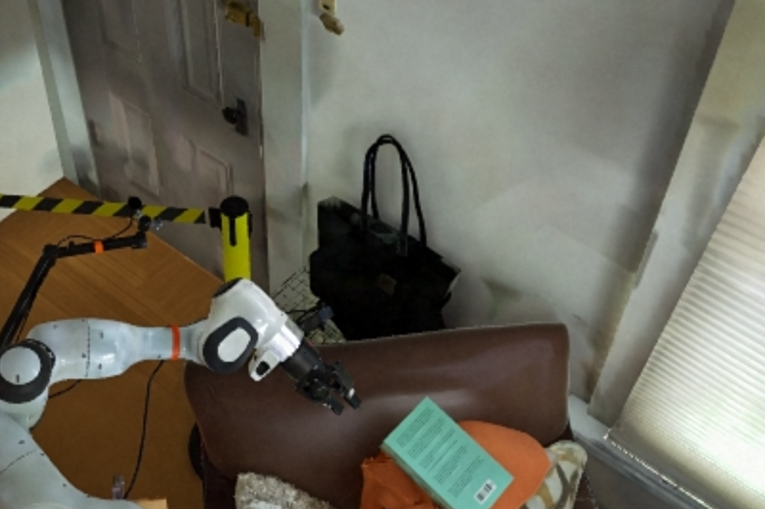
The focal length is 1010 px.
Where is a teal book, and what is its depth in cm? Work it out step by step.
Position in the image: (442, 442)
Edges: (401, 421), (491, 505)
Size in the image = √((491 − 401)² + (505 − 421)²) = 123 px
True size ≈ 23.5 cm
Distance from the camera = focal length × true size ÷ size in the image = 1010 × 23.5 ÷ 123 = 193.0 cm
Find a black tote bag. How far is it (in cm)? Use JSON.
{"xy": [442, 274], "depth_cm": 251.9}
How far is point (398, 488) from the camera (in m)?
2.05
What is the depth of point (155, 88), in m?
3.09
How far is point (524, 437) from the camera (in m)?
2.18
